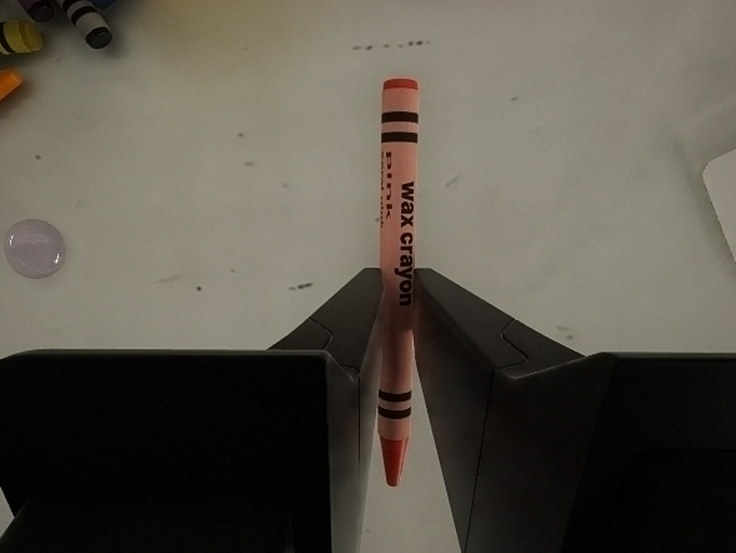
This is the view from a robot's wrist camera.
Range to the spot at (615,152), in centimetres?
That's 15.9 centimetres.
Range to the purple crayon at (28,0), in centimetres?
That's 14.1 centimetres.
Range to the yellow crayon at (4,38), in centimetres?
That's 14.3 centimetres.
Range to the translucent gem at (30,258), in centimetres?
That's 15.2 centimetres.
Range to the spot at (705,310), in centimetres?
That's 16.9 centimetres.
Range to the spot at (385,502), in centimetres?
That's 17.9 centimetres.
